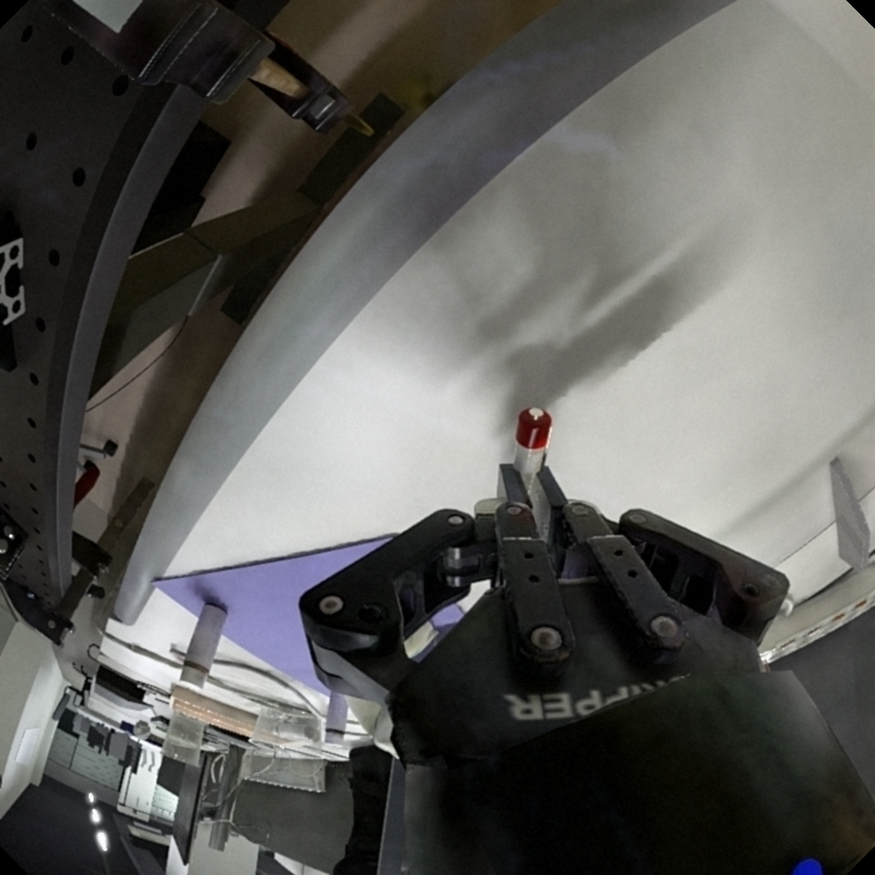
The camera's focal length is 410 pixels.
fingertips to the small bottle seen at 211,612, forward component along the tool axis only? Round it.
0.07 m

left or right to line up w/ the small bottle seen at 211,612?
left

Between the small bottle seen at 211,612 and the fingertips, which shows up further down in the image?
the small bottle seen at 211,612

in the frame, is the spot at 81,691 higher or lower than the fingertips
lower

